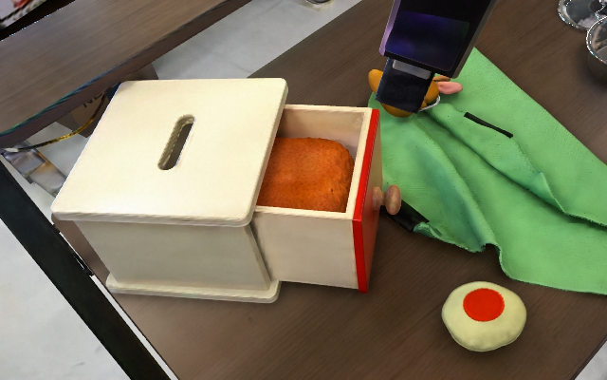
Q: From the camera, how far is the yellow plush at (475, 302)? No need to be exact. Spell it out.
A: Forty-one centimetres
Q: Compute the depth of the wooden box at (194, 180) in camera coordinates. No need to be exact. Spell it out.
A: Forty-three centimetres
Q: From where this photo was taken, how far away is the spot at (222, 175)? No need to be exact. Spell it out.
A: Forty-three centimetres
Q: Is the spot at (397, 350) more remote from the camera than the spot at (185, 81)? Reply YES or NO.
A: NO
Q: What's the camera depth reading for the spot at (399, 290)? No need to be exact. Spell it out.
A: Forty-seven centimetres
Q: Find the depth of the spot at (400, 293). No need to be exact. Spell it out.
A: Forty-six centimetres
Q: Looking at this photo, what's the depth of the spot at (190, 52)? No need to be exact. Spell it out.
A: Two hundred five centimetres
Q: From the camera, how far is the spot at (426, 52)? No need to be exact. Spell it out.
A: Twenty-two centimetres
